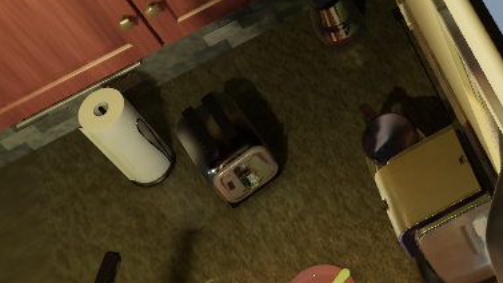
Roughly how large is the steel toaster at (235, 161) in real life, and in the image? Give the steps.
Physical size ≈ 25.7 cm
Edge pixels: (196, 106), (257, 192)
Size in pixels = √((257 − 196)² + (192 − 106)²) = 105 px
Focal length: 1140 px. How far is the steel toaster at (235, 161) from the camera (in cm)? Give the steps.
Depth = focal length × physical size / size in pixels = 1140 × 25.7 / 105 = 279.0 cm
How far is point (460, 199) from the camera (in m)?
2.23
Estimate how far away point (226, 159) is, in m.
2.67
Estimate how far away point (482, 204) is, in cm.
223.4
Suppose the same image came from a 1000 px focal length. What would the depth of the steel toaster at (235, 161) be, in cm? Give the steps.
Depth = focal length × physical size / size in pixels = 1000 × 25.7 / 105 = 244.8 cm
